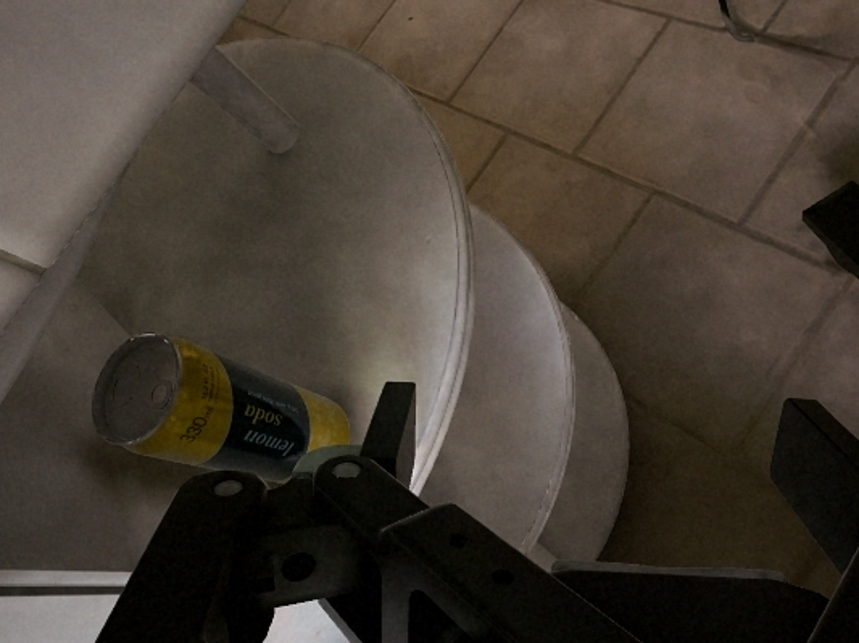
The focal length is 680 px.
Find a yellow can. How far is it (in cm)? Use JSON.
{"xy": [231, 406], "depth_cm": 32.6}
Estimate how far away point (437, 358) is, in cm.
42.1
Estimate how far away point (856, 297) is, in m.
0.90
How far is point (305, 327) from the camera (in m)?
0.47
